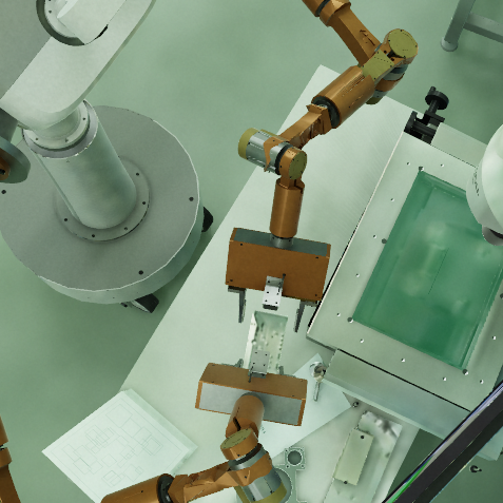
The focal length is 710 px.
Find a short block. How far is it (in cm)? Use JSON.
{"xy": [352, 449], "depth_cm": 144.9}
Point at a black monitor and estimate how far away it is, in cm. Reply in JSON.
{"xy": [499, 410], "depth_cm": 91.7}
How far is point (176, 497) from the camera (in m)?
0.905
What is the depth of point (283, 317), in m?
1.199
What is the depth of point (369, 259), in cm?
132.5
